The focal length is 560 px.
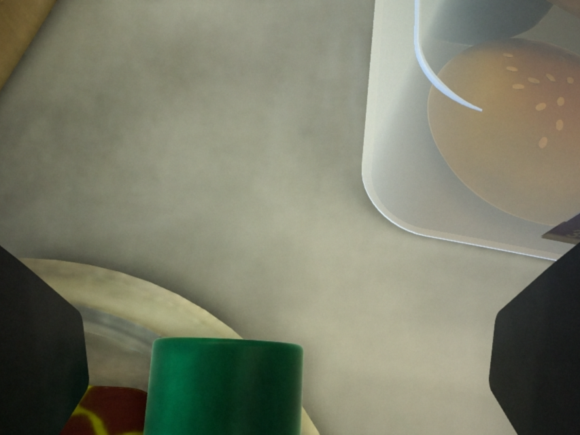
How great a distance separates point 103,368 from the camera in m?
0.13

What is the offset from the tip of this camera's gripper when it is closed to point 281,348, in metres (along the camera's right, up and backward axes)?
(-0.001, -0.005, -0.022)

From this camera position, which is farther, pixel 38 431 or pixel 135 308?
pixel 135 308

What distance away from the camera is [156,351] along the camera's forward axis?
10.3 cm

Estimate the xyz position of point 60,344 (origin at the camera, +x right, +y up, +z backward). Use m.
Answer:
(-0.029, -0.016, -0.071)

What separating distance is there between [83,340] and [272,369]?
3.4cm

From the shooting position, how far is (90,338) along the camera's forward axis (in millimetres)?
127

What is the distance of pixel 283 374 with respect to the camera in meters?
0.10

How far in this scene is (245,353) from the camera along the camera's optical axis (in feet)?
0.32

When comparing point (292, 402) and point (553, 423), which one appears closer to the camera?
point (553, 423)

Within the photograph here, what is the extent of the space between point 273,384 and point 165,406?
0.02 meters

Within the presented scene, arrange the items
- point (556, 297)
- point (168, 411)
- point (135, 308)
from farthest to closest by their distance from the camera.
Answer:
point (135, 308) > point (168, 411) > point (556, 297)

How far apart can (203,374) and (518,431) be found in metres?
0.05

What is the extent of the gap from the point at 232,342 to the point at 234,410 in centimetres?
1.1

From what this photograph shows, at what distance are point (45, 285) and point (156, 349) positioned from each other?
4.1 cm

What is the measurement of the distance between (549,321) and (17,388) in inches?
2.30

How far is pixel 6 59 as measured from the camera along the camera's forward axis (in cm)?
16.7

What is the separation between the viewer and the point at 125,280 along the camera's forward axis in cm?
12.9

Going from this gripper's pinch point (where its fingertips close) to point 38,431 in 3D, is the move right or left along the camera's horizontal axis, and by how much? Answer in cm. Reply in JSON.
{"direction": "left", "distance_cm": 2.9}

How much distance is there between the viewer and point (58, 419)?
7.0 cm

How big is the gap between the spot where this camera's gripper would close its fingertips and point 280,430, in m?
0.03

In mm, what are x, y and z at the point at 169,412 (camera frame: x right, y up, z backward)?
(-21, -34, -96)

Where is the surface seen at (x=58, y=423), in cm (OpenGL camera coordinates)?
(-2.9, -2.6, -7.0)

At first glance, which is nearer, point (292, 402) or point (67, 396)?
point (67, 396)

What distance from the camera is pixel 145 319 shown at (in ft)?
0.41

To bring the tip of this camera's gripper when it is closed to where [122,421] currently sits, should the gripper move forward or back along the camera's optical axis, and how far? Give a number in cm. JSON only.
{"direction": "forward", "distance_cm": 3.6}

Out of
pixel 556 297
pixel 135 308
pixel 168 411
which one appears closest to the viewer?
pixel 556 297
